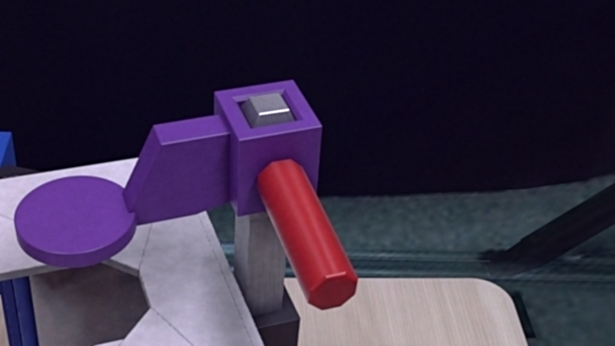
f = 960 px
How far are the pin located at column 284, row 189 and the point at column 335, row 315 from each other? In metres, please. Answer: 0.357
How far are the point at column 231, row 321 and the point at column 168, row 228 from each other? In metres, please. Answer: 0.050
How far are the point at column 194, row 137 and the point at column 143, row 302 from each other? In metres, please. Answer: 0.155
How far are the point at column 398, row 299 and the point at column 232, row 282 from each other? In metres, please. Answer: 0.327
